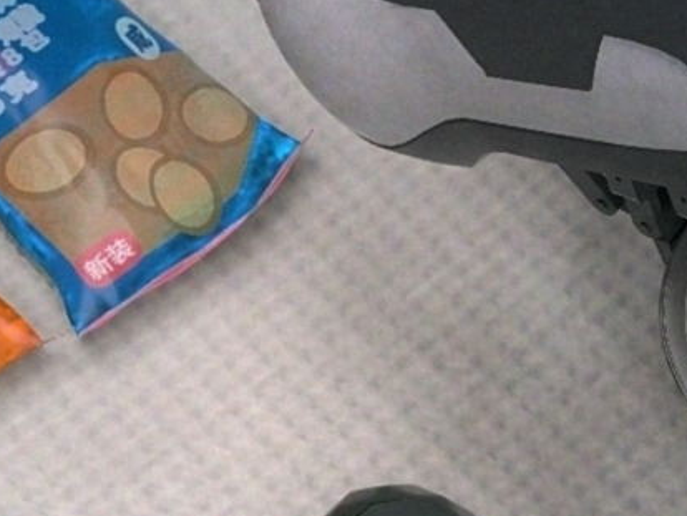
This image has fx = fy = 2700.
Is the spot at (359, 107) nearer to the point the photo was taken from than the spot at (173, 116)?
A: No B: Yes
B: Yes
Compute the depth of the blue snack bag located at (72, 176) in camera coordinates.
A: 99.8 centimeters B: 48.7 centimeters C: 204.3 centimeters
A: 99.8 centimeters
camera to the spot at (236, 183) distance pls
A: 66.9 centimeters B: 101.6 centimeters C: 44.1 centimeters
B: 101.6 centimeters
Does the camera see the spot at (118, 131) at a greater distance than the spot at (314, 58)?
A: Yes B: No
A: Yes
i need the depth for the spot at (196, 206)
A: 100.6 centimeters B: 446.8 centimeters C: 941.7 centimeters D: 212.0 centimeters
A: 100.6 centimeters
